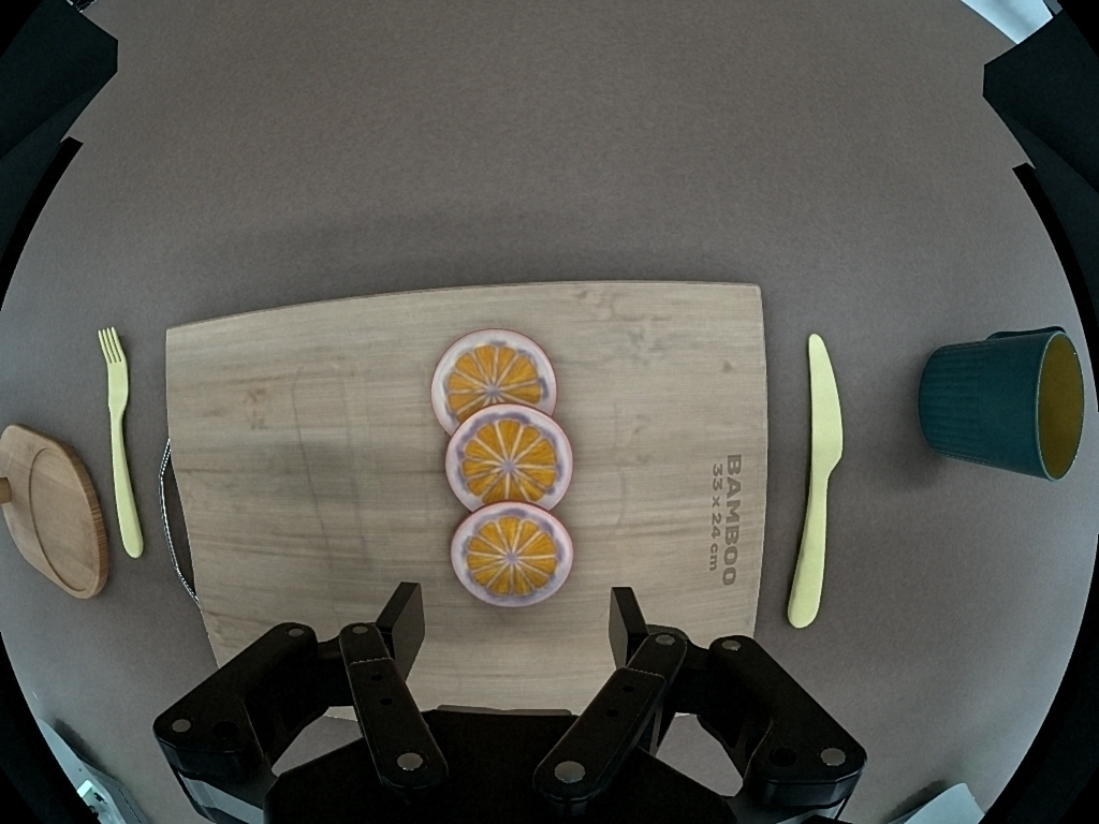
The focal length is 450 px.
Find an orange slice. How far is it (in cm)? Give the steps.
Location: (492, 558)
Endpoints: (450, 553), (574, 553)
Apparent size = 574 - 450 = 124 px
Physical size ~ 5.6 cm
Distance = focal length * physical size / apparent size = 450 * 5.6 / 124 = 20.3 cm
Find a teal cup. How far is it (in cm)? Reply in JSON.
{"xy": [976, 393], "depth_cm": 17.0}
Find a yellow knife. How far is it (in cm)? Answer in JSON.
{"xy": [830, 424], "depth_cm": 21.8}
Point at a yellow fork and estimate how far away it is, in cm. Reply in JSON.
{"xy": [132, 529], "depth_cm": 20.6}
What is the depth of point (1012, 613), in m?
0.240
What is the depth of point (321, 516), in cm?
19.9
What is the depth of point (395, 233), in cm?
21.2
